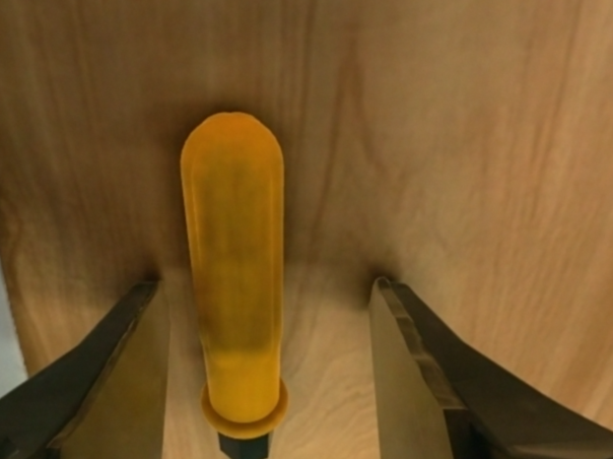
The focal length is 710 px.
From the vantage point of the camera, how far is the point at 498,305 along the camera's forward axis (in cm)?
15.6

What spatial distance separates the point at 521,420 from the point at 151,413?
0.222 feet

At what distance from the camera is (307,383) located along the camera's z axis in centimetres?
17.1

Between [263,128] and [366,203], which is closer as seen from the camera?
[263,128]

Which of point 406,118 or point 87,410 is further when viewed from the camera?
point 406,118

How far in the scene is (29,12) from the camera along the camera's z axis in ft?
0.341

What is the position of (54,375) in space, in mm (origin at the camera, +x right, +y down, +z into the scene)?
(-34, 20, 93)

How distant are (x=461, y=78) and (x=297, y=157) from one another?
30 mm

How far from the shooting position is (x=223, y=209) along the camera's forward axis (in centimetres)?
11.2

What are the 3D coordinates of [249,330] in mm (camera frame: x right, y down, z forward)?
(-11, 19, 131)

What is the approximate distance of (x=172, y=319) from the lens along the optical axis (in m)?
0.152

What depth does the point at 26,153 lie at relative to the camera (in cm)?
12.1

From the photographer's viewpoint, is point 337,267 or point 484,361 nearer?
point 484,361

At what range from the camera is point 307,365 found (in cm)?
16.6

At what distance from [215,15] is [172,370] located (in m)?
0.089

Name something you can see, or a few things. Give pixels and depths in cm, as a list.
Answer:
- yellow screwdriver [248, 309]: 12.7 cm

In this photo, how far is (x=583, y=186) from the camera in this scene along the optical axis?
0.443 feet
